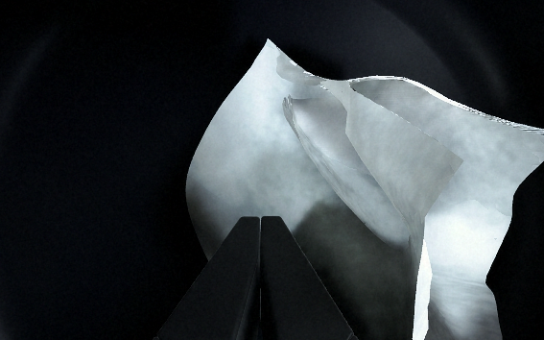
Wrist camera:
Seen from the camera, which is farther off, the point at 136,337 or the point at 482,281? Answer in a sentence.
Answer:
The point at 136,337 sits farther back.
distance from camera to the point at 224,279 in cm? Tell me briefly.
Answer:
Close to 6.6 cm.
What's the depth to the point at 430,0 in cm? Answer in a sentence.
Answer:
That's 13.9 cm.
Check if the point at 9,263 is closer to camera than the point at 225,167. True or false?
Answer:
False.
How far does the point at 201,36 lie from the point of view of this shot in cm? Answer in a sentence.
Answer:
It's roughly 14.2 cm from the lens.
